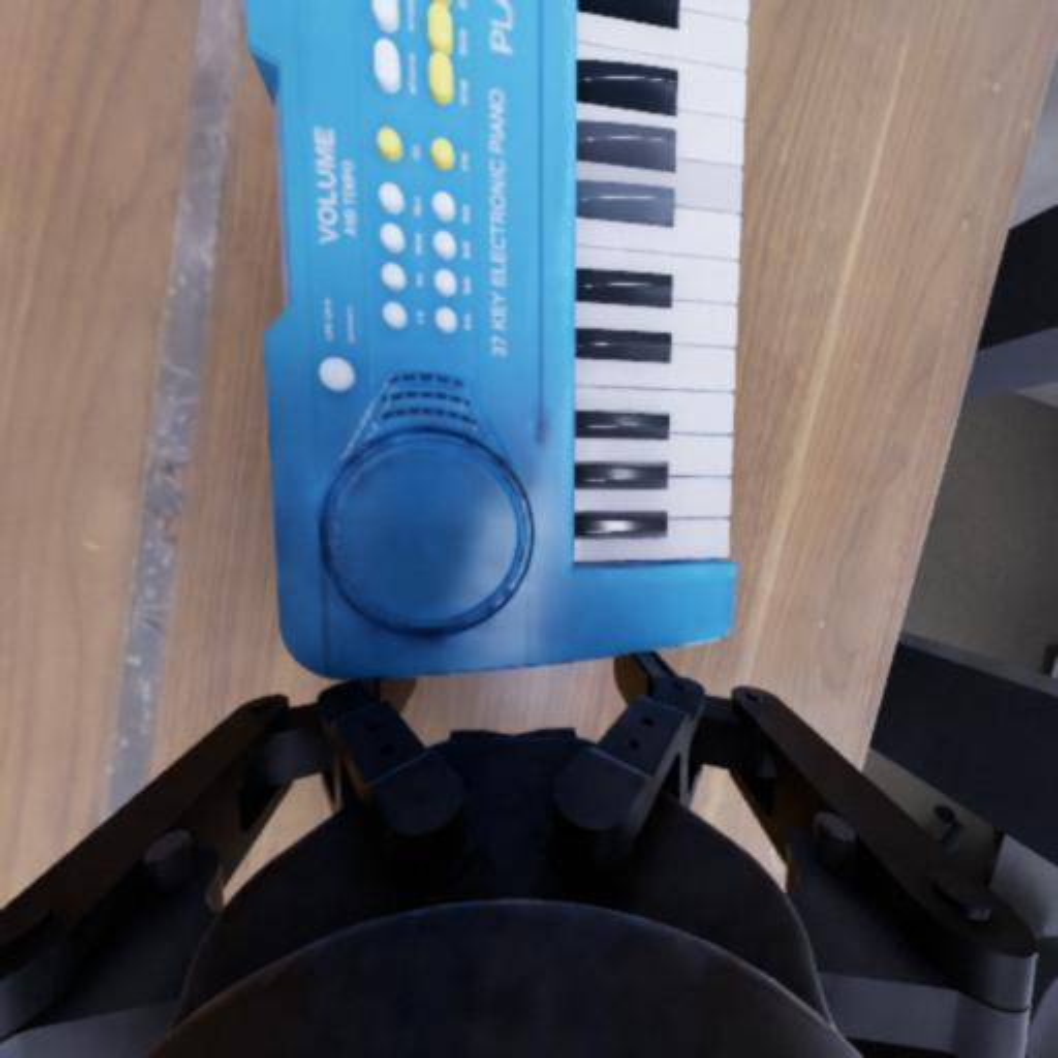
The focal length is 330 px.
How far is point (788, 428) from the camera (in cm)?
21.1
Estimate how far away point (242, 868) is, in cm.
19.1
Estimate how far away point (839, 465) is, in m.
0.218
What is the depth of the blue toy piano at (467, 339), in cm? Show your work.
Physical size: about 16.0 cm
Opposite edges: (262, 339), (735, 339)
Apparent size = 735 - 262 = 473 px
Depth = focal length * physical size / apparent size = 330 * 16.0 / 473 = 11.2 cm
